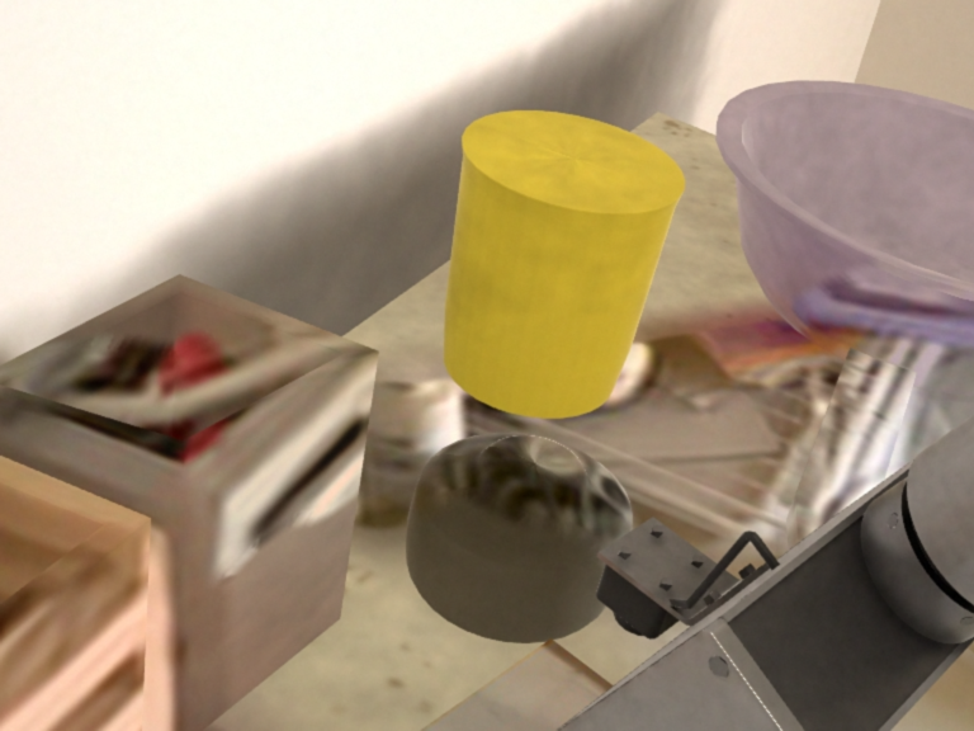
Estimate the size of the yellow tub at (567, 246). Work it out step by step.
True size ≈ 15.2 cm
Edges: (547, 418), (578, 115)
Size in pixels = √((578 - 547)² + (418 - 115)²) = 305 px
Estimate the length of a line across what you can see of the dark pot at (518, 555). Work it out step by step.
True size ≈ 8.3 cm
Edges: (481, 636), (546, 437)
Size in pixels = √((546 - 481)² + (636 - 437)²) = 209 px
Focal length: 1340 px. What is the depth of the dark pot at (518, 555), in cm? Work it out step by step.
Depth = focal length · true size / size in pixels = 1340 · 8.3 / 209 = 53.2 cm
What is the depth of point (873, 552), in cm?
33.0
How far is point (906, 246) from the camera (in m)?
0.92
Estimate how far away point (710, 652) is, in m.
0.29
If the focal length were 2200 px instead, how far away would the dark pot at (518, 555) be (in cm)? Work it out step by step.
Depth = focal length · true size / size in pixels = 2200 · 8.3 / 209 = 87.4 cm
